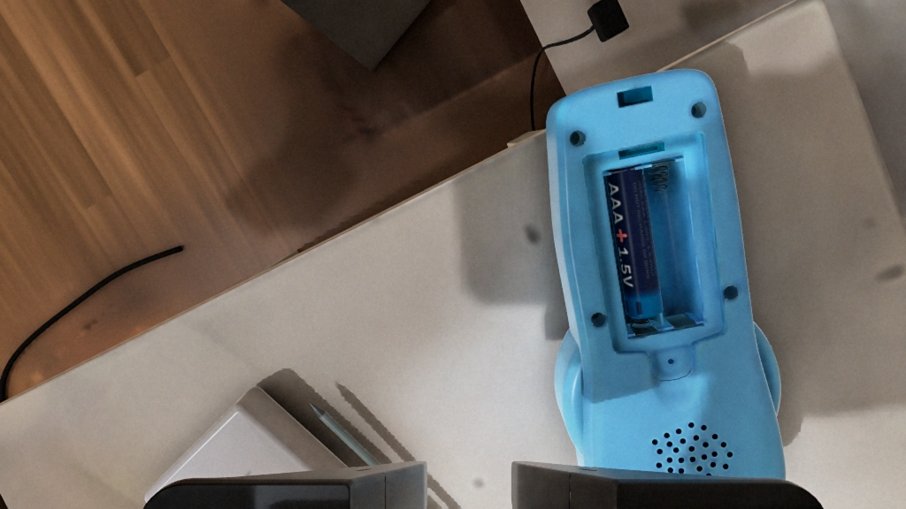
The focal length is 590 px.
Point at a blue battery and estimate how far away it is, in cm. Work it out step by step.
Pixel: (632, 274)
Endpoints: (615, 245), (653, 239)
Apparent size = √((653 − 615)² + (245 − 239)²) = 38 px
True size ≈ 1.1 cm
Depth = focal length × true size ÷ apparent size = 590 × 1.1 ÷ 38 = 17.1 cm
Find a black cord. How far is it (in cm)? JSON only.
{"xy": [74, 303], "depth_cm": 94.8}
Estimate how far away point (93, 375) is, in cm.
21.1
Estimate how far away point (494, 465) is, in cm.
21.5
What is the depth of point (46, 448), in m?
0.217
